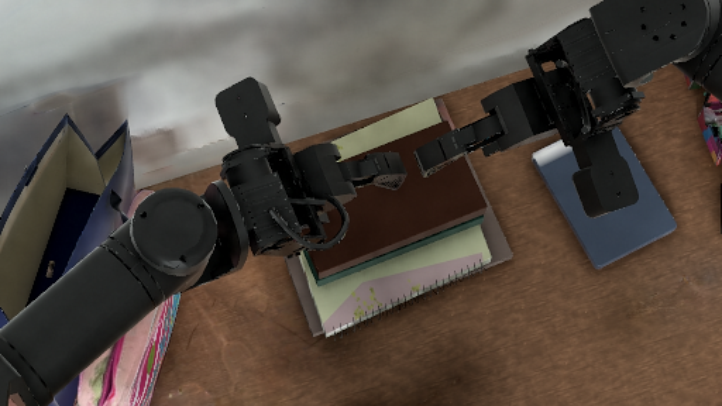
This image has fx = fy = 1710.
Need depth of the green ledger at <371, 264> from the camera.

Estimated at 1.85 m.

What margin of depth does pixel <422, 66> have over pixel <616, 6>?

Close to 0.44 m.

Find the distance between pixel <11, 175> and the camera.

1.84 m.

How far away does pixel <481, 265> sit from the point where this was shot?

Close to 1.86 m.

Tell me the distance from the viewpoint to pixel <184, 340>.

Its depth is about 1.86 m.

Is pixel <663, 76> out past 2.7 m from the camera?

No.

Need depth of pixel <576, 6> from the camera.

Looks like 1.92 m.

